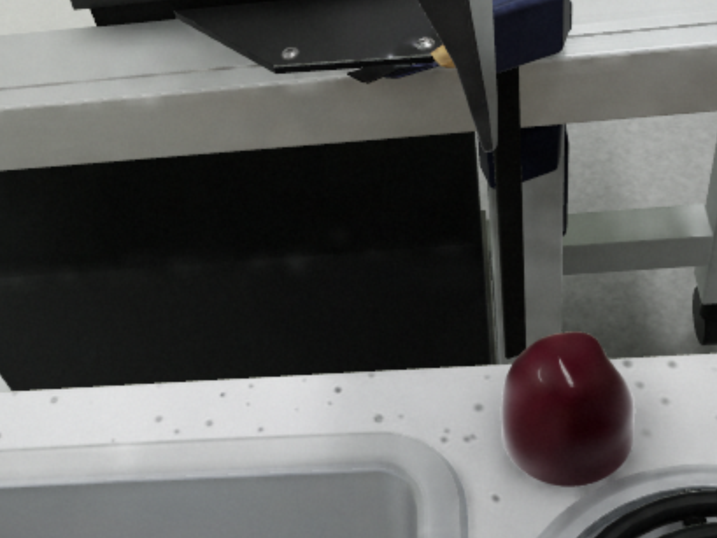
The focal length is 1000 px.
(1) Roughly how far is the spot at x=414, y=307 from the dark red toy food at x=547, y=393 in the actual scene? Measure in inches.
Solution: about 12.8 inches
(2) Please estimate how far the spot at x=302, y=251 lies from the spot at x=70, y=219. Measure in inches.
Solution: about 6.2 inches
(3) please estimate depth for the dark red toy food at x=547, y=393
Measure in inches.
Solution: about 11.4 inches
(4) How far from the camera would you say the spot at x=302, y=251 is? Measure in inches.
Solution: about 23.2 inches
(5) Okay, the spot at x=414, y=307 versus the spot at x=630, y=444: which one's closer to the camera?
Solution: the spot at x=630, y=444
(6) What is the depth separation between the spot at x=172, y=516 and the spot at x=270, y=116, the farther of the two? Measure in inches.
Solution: about 4.9 inches
